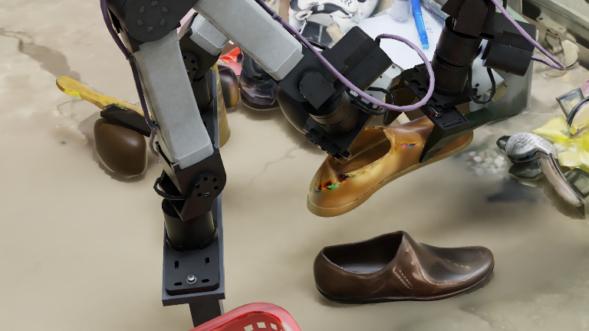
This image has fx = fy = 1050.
> If I'm looking through this camera, how far away is the spot at pixel (367, 176), in cm? Answer in JSON.
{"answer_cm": 148}
> Estimate the camera's range to the brown leather shoe seen at (403, 280). [cm] Answer in JSON.
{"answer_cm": 152}
> So how far away from us is the spot at pixel (320, 82) in this picture, in cm? Answer in JSON.
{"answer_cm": 131}
> How much is the distance from the spot at pixel (367, 176) to the spot at pixel (398, 141), in cm? Answer in JSON.
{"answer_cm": 7}
> how far away is the spot at pixel (398, 141) from the camera in this shot
[cm] Answer in JSON.
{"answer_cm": 150}
> Depth estimate for the spot at pixel (281, 99), please. [cm] Answer in JSON.
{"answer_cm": 186}
> What's the distance to the spot at pixel (534, 34) from the camera position, in cm? Answer in JSON.
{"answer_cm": 143}
